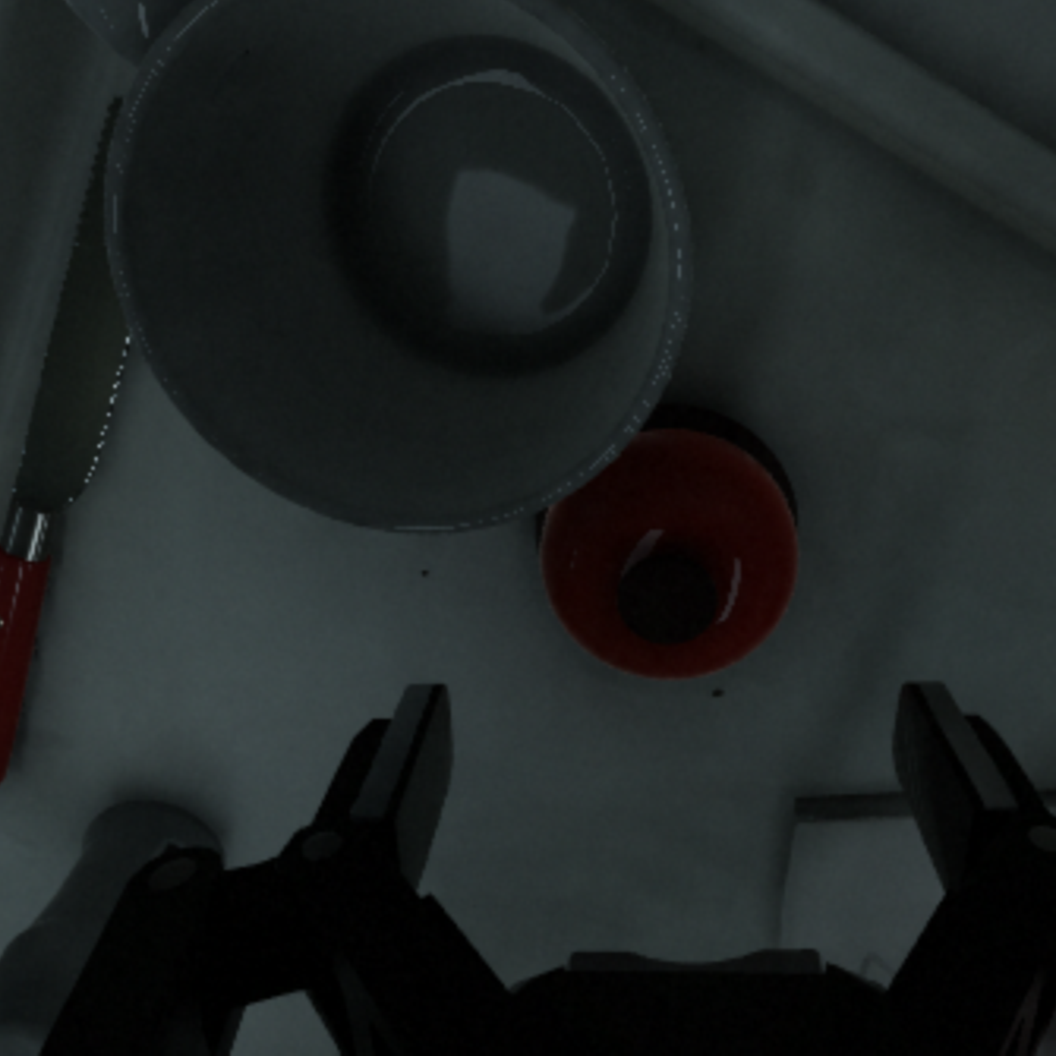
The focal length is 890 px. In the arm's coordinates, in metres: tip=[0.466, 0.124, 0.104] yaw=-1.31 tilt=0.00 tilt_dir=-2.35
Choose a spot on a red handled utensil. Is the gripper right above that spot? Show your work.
Red handled utensil: pixel (67, 414)
Where the gripper would land: (667, 615)
Error right in the image ~ -0.151 m
Error up in the image ~ 0.035 m
Image right, in the arm's axes = (cos(yaw), sin(yaw)) = (cos(-1.31), sin(-1.31)) = (0.258, -0.966)
Image up, in the arm's axes = (-sin(yaw), cos(yaw)) = (0.966, 0.258)
Move = error right * image right + error up * image up = -0.151 * (0.258, -0.966) + 0.035 * (0.966, 0.258) = (-0.005, 0.155) m
New position = tip + move = (0.466, 0.124) + (-0.005, 0.155) = (0.461, 0.279) m
Distance to move = sqrt((-0.005)**2 + 0.155**2) = 0.155 m
Lined up (within 0.02 m)? 0.155 >= 0.02, so no
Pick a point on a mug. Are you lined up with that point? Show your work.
Mug: pixel (439, 237)
Where the gripper would land: (667, 615)
Error right in the image ~ -0.052 m
Error up in the image ~ 0.079 m
Image right, in the arm's axes = (cos(yaw), sin(yaw)) = (cos(-1.31), sin(-1.31)) = (0.258, -0.966)
Image up, in the arm's axes = (-sin(yaw), cos(yaw)) = (0.966, 0.258)
Move = error right * image right + error up * image up = -0.052 * (0.258, -0.966) + 0.079 * (0.966, 0.258) = (0.063, 0.071) m
New position = tip + move = (0.466, 0.124) + (0.063, 0.071) = (0.529, 0.195) m
Distance to move = sqrt(0.063**2 + 0.071**2) = 0.095 m
Lined up (within 0.02 m)? 0.095 >= 0.02, so no
